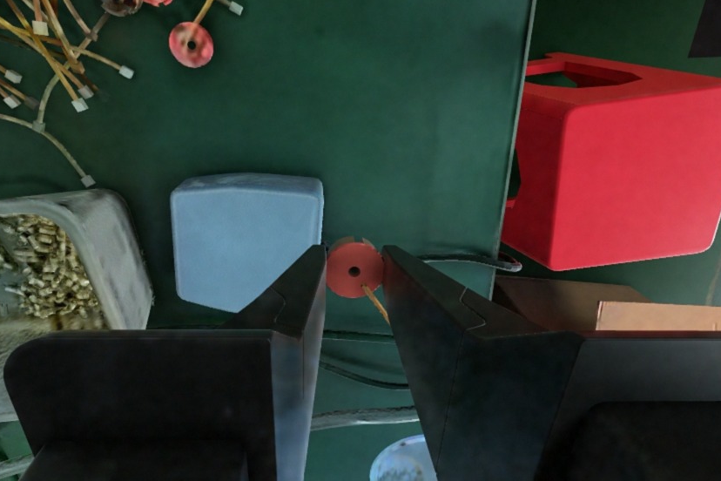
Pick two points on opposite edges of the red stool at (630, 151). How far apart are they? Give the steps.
True size ≈ 33.1 cm
Endpoints: (613, 263), (644, 65)
Apparent size = √((644 − 613)² + (263 − 65)²) = 200 px
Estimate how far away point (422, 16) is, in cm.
17.8
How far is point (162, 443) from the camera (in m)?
0.04
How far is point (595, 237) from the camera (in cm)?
52.2
